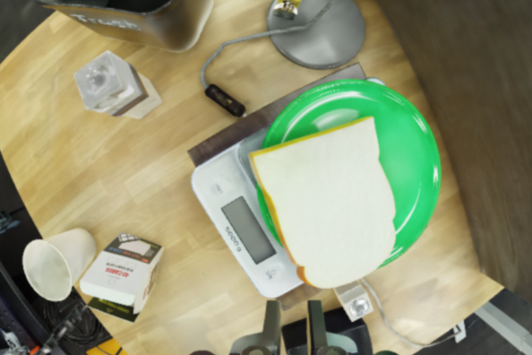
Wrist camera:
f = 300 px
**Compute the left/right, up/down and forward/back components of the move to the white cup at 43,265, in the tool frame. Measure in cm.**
left: 37.0 centimetres / down: 6.8 centimetres / forward: 17.2 centimetres

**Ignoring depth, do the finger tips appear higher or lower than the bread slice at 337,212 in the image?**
lower

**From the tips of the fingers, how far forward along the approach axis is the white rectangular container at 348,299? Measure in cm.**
23.5 centimetres

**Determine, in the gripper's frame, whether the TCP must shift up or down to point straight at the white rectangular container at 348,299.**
down

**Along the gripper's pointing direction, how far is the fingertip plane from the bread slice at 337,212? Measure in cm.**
10.3 centimetres

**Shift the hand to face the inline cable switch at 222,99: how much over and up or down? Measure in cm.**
left: 9.4 centimetres / up: 13.9 centimetres

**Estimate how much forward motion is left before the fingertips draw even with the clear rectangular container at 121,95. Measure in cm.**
14.9 centimetres

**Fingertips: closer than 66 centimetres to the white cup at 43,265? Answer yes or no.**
yes

